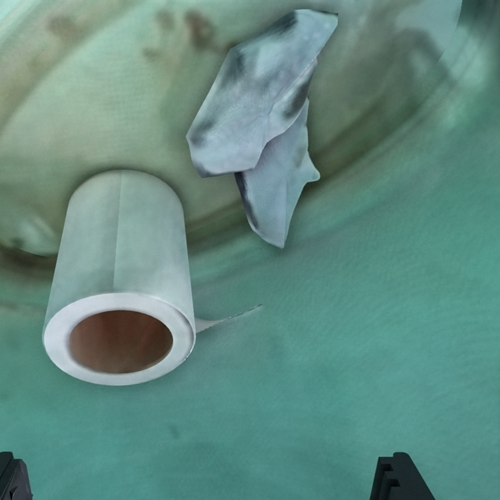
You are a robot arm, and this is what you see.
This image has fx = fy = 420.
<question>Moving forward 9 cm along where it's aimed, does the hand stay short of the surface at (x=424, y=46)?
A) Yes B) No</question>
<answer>A)</answer>
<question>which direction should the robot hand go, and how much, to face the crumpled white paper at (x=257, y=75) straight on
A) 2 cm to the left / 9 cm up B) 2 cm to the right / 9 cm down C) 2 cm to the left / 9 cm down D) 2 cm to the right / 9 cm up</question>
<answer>D)</answer>
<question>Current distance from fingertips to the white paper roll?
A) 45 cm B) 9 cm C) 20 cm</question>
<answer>B)</answer>
